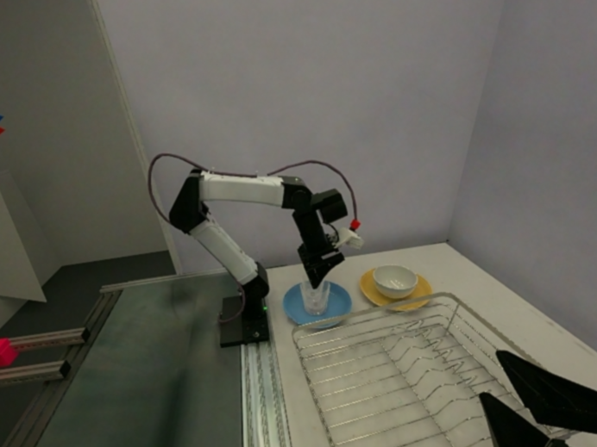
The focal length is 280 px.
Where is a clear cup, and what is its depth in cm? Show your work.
Position in the image: (314, 306)
Edges: (303, 299), (327, 295)
Size in the image = √((327 - 303)² + (299 - 295)²) = 24 px
True size ≈ 7.0 cm
Distance from the camera = focal length × true size / size in the image = 280 × 7.0 / 24 = 81.7 cm
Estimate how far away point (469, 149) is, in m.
0.913
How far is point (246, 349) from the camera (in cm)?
72.6
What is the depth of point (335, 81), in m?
0.817
